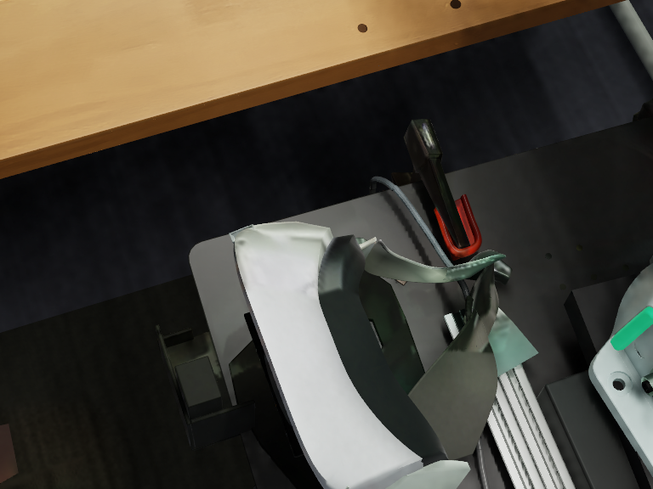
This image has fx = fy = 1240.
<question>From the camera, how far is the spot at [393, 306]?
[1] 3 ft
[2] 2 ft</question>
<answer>1</answer>
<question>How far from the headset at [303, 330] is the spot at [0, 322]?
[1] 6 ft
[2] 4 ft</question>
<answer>2</answer>
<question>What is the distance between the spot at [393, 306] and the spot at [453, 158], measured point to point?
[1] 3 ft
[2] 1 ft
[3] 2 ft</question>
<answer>1</answer>
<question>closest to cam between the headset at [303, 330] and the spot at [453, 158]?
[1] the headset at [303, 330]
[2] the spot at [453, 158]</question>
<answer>1</answer>
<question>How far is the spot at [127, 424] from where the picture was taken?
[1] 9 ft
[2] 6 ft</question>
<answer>2</answer>
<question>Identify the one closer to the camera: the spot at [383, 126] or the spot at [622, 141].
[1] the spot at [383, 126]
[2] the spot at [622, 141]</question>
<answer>2</answer>
